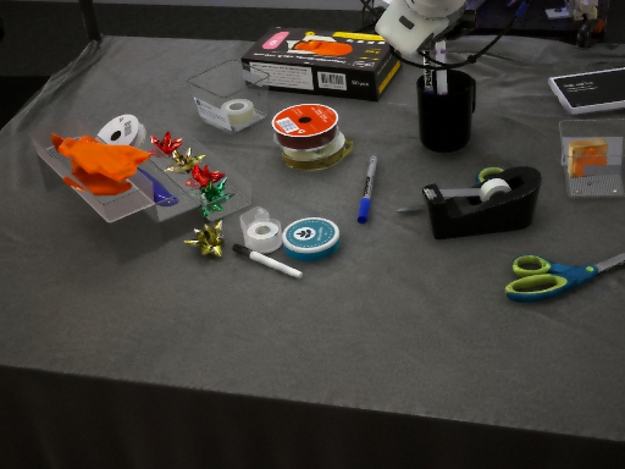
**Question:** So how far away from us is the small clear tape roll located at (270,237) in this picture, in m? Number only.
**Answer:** 1.49

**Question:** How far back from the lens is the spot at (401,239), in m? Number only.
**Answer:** 1.49

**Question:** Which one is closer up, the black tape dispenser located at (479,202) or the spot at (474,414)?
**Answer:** spot at (474,414)

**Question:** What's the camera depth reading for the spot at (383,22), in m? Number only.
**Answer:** 1.43

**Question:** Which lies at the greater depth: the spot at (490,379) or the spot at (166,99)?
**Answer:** spot at (166,99)

